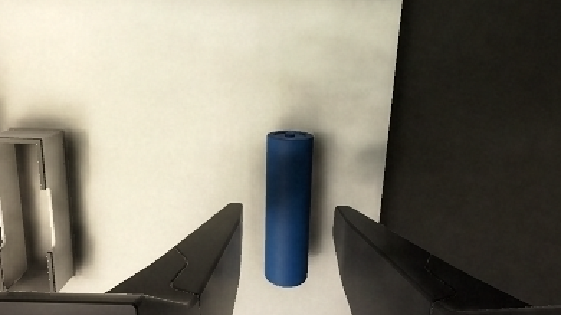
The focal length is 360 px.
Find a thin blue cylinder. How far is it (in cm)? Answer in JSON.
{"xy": [295, 248], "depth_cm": 11.5}
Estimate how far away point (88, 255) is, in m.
0.133
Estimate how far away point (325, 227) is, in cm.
13.0
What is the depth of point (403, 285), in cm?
6.6
